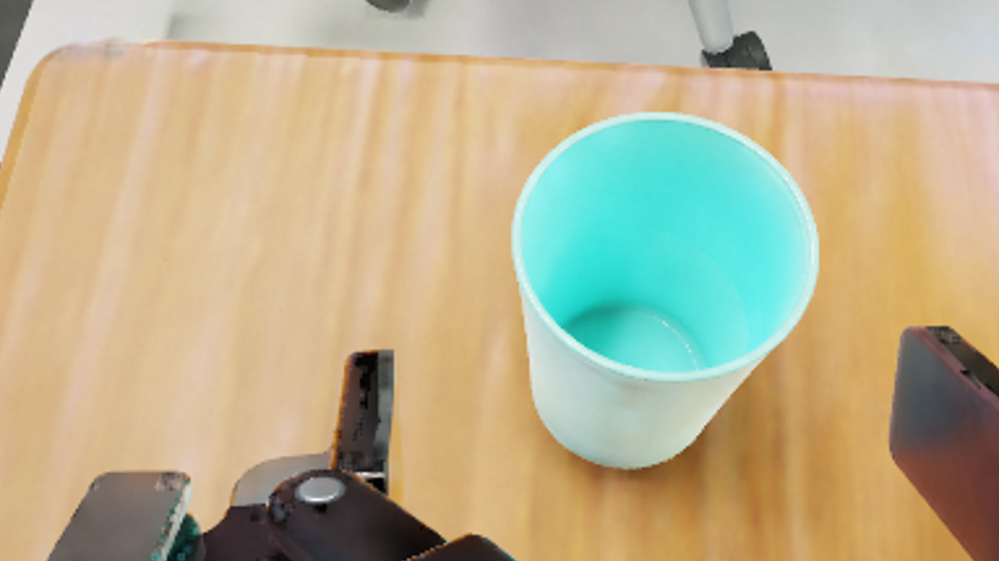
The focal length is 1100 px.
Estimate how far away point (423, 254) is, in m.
0.255
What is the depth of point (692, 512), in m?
0.227
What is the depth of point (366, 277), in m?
0.253
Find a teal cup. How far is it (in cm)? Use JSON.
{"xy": [627, 358], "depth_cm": 23.9}
